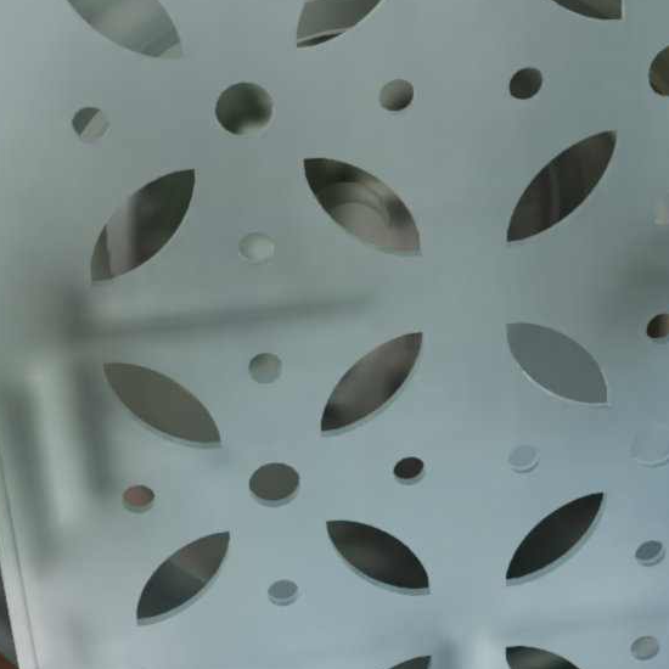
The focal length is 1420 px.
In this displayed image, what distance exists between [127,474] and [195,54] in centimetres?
4.3

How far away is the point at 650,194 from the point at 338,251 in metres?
0.030

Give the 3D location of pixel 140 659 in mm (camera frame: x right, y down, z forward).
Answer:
(-21, 34, 151)

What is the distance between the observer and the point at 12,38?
11.9 centimetres

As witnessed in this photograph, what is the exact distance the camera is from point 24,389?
0.135m

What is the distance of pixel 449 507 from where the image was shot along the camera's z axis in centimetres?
14.7

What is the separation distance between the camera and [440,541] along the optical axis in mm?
149

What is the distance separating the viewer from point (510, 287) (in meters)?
0.136

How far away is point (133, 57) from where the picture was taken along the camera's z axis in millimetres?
122

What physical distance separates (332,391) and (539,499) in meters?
0.026

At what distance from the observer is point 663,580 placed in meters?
0.154

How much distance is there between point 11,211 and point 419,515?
52 mm

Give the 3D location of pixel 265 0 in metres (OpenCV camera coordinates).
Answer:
(-0.006, -0.029, 0.121)

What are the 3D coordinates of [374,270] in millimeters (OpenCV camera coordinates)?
(4, -6, 134)

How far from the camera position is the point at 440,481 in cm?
14.5

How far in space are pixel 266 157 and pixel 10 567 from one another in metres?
0.050

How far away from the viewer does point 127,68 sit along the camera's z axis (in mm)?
122
